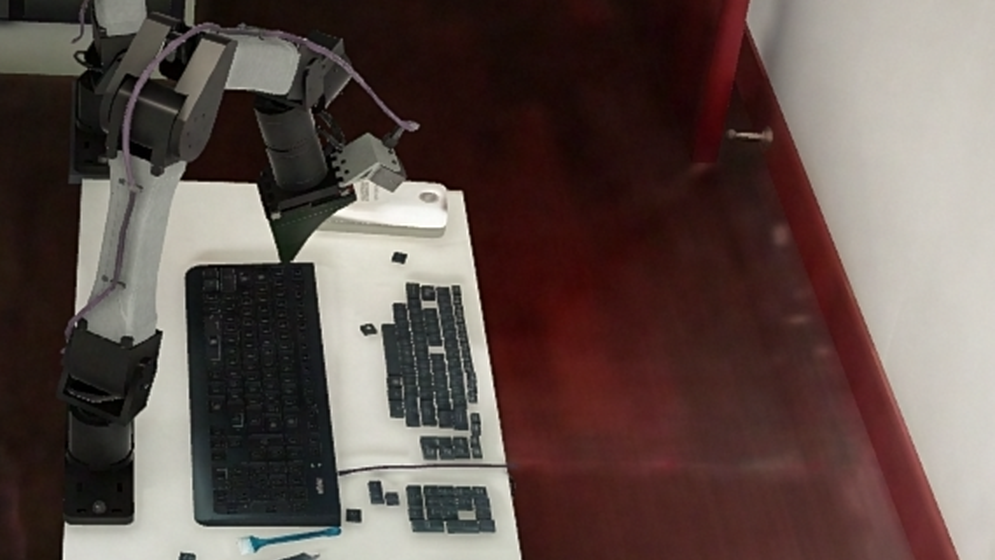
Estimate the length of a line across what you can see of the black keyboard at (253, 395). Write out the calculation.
Actual size ≈ 14.7 cm
Opposite edges: (189, 398), (328, 393)
Apparent size = √((328 − 189)² + (398 − 393)²) = 139 px
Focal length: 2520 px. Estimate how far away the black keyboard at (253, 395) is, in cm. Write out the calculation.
Distance = focal length × actual size ÷ apparent size = 2520 × 14.7 ÷ 139 = 266.5 cm
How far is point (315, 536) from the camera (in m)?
2.498
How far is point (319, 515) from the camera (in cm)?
250.4
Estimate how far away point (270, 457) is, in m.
2.580
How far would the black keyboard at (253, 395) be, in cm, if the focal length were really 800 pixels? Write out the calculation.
Distance = focal length × actual size ÷ apparent size = 800 × 14.7 ÷ 139 = 84.6 cm
